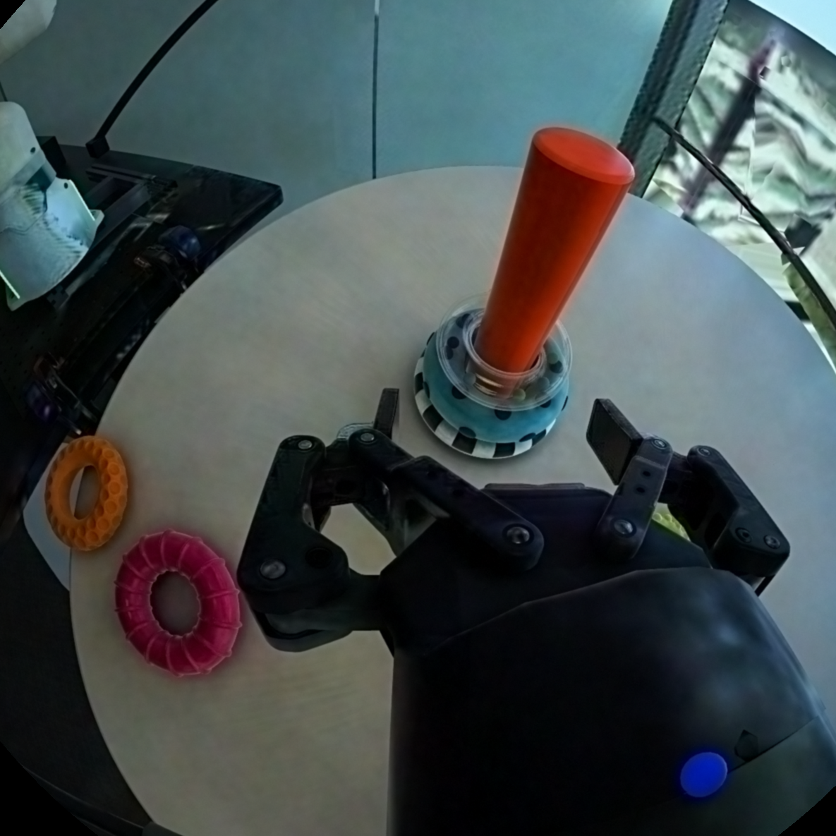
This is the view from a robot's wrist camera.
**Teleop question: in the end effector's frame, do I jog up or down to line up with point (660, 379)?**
down

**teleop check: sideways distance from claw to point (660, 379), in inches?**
right: 7

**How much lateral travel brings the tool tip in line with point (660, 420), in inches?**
right: 6

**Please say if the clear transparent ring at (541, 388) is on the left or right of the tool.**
right

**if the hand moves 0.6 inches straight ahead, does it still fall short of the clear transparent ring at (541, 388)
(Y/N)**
Y

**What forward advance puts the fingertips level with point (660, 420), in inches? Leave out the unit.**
4

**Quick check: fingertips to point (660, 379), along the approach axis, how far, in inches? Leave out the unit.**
5

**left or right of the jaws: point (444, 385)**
left

